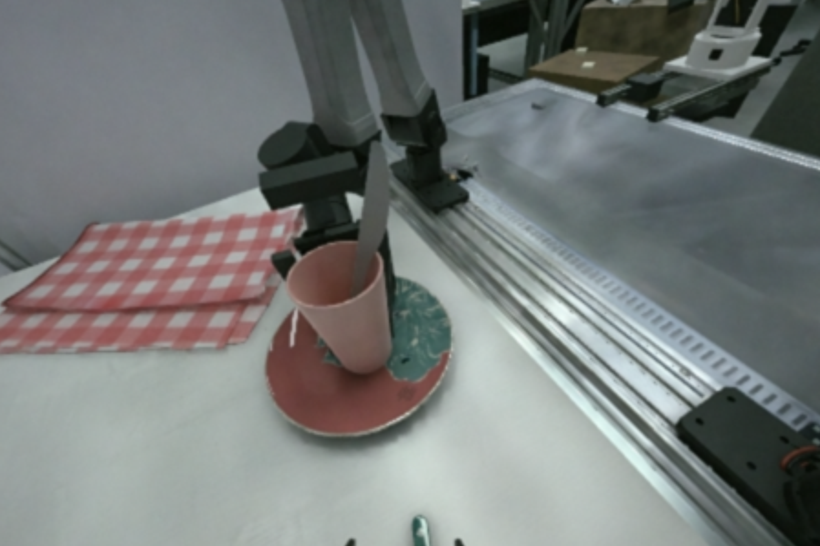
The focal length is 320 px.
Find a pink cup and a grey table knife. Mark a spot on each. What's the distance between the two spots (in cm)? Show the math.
Pink cup: at (353, 327), depth ≈ 28.7 cm
Grey table knife: at (377, 210), depth ≈ 27.0 cm
Offset across the image ≈ 10.1 cm
Depth offset = 28.7 − 27.0 = 1.7 cm
Total distance = √(offset across the image² + depth offset²) = √(10.1² + 1.7²) = 10.2 cm
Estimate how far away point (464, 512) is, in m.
0.272
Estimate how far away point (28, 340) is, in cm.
47.5
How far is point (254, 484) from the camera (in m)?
0.308
